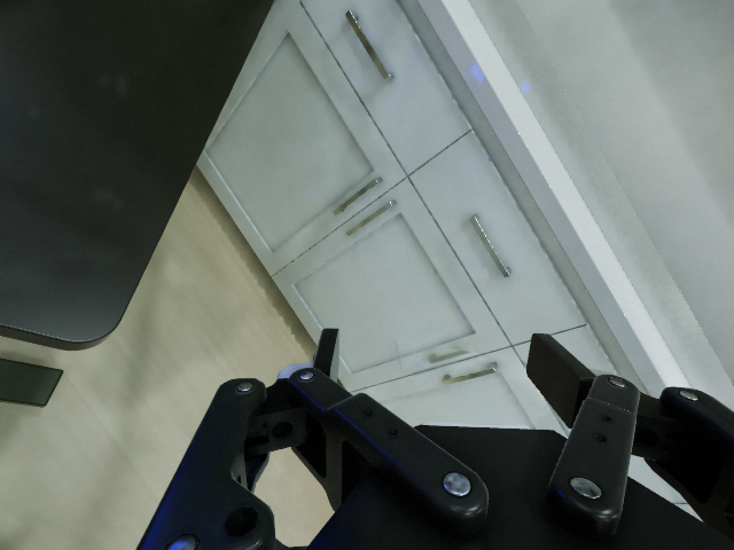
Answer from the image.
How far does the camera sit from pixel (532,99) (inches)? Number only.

44.3

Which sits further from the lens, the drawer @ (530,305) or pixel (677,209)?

pixel (677,209)

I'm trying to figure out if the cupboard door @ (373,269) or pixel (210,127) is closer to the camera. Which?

pixel (210,127)

